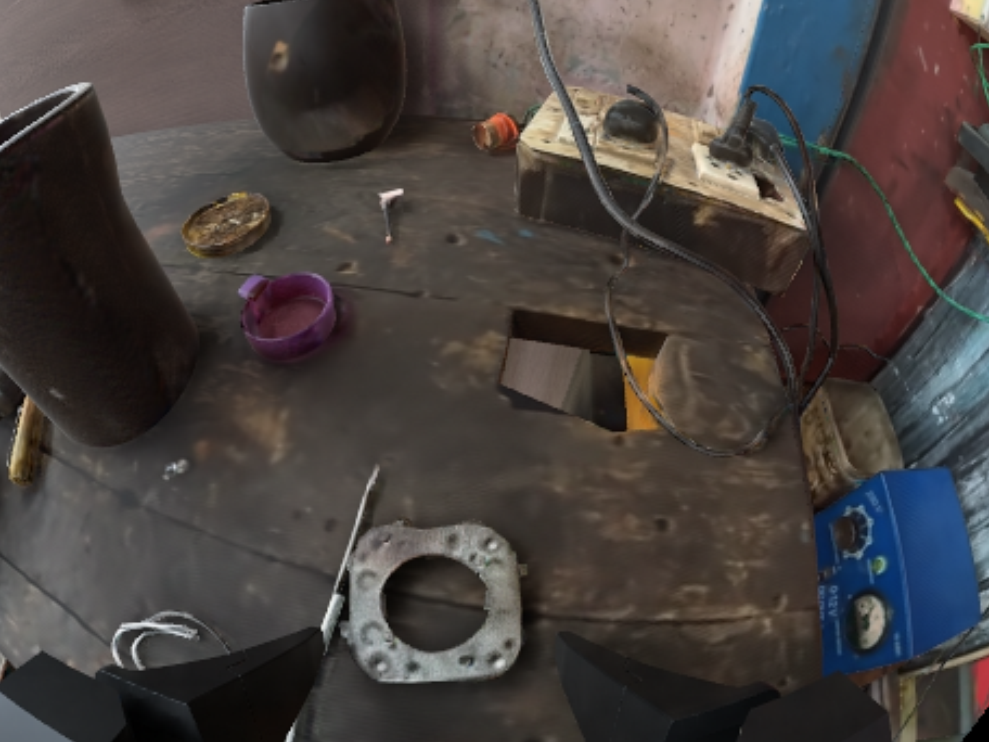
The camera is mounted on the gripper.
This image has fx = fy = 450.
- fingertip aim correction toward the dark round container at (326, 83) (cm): 9.8 left, 30.4 up
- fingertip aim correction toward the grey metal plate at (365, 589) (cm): 2.7 left, 1.0 up
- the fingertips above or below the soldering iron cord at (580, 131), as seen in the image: below
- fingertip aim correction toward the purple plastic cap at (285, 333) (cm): 9.1 left, 10.5 up
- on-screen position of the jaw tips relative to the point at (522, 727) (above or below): above
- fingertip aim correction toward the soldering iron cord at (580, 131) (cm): 7.6 right, 21.9 up
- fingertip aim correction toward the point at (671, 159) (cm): 15.8 right, 22.8 up
